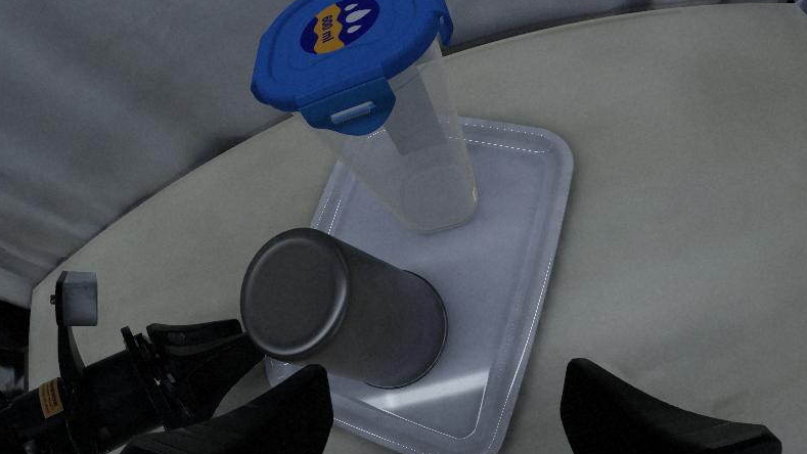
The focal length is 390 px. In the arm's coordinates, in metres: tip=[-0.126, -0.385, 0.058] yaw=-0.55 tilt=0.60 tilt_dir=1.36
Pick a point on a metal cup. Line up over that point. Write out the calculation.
Metal cup: at (385, 330)
Going straight down, the gripper lands at: (492, 381)
Error right in the picture ≈ -0.042 m
Error up in the picture ≈ 0.027 m
Picture right, in the arm's axes = (cos(yaw), sin(yaw)) = (cos(-0.55), sin(-0.55)) = (0.853, -0.523)
Picture up, in the arm's axes = (-sin(yaw), cos(yaw)) = (0.523, 0.853)
Move = error right × picture right + error up × picture up = -0.042 × (0.853, -0.523) + 0.027 × (0.523, 0.853) = (-0.022, 0.045) m
New position = tip + move = (-0.126, -0.385) + (-0.022, 0.045) = (-0.148, -0.340) m
Distance to move = √((-0.022)² + 0.045²) = 0.050 m
Lined up already (within 0.02 m)? 0.050 ≥ 0.02, so no
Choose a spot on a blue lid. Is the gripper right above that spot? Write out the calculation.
Blue lid: at (343, 17)
Going straight down, the gripper lands at: (492, 381)
Error right in the picture ≈ -0.034 m
Error up in the picture ≈ 0.142 m
Picture right, in the arm's axes = (cos(yaw), sin(yaw)) = (cos(-0.55), sin(-0.55)) = (0.853, -0.523)
Picture up, in the arm's axes = (-sin(yaw), cos(yaw)) = (0.523, 0.853)
Move = error right × picture right + error up × picture up = -0.034 × (0.853, -0.523) + 0.142 × (0.523, 0.853) = (0.045, 0.139) m
New position = tip + move = (-0.126, -0.385) + (0.045, 0.139) = (-0.081, -0.246) m
Distance to move = √(0.045² + 0.139²) = 0.146 m
Lined up (within 0.02 m)? 0.146 ≥ 0.02, so no
